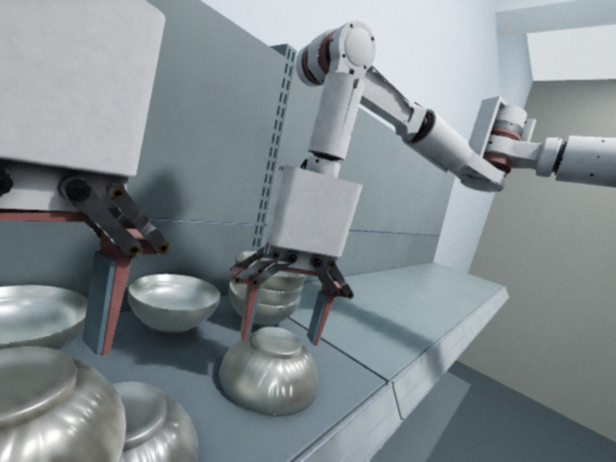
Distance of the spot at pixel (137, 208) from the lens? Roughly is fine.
around 17 cm
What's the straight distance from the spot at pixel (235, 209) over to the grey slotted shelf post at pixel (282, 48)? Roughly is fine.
around 30 cm
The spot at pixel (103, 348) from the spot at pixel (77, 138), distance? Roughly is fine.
around 12 cm
